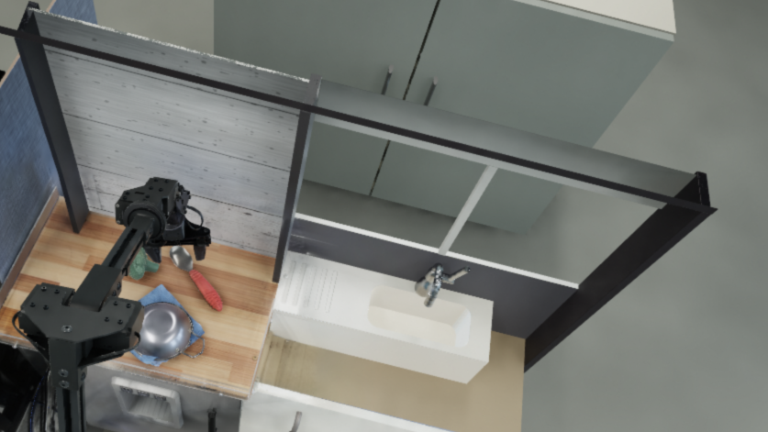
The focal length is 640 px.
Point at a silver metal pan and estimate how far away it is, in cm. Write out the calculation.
Location: (159, 334)
Edge pixels: (165, 360), (180, 307)
Size in pixels = √((180 - 165)² + (360 - 307)²) = 55 px
Physical size ≈ 8.3 cm
Distance from the camera = focal length · physical size / size in pixels = 640 · 8.3 / 55 = 96.6 cm
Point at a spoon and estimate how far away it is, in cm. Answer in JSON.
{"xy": [178, 257], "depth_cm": 104.9}
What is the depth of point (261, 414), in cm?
114.0
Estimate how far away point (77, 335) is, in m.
0.559
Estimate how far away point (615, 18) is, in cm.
120.4
